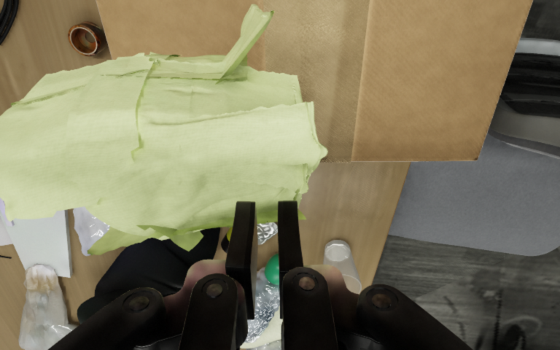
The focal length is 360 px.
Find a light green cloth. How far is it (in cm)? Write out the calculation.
Pixel: (99, 144)
Endpoints: (5, 204), (306, 102)
Size in the image = √((306 − 5)² + (204 − 102)²) = 318 px
True size ≈ 14.1 cm
Depth = focal length × true size ÷ size in the image = 360 × 14.1 ÷ 318 = 16.0 cm
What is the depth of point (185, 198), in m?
0.164
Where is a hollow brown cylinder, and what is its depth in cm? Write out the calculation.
Pixel: (84, 26)
Endpoints: (71, 46), (102, 31)
Size in the image = √((102 − 71)² + (46 − 31)²) = 34 px
True size ≈ 5.4 cm
Depth = focal length × true size ÷ size in the image = 360 × 5.4 ÷ 34 = 57.2 cm
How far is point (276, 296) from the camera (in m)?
0.816
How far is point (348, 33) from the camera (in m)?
0.304
